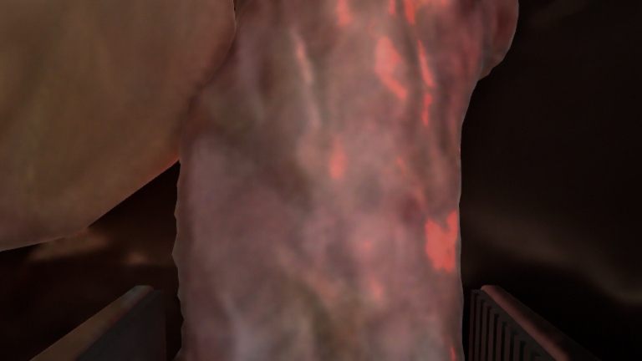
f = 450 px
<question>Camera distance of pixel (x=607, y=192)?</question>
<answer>approximately 14.1 cm</answer>
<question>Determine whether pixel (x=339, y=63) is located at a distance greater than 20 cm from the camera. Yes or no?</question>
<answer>no</answer>
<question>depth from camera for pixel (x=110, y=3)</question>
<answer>approximately 9.2 cm</answer>
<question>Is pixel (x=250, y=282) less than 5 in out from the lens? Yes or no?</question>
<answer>yes</answer>
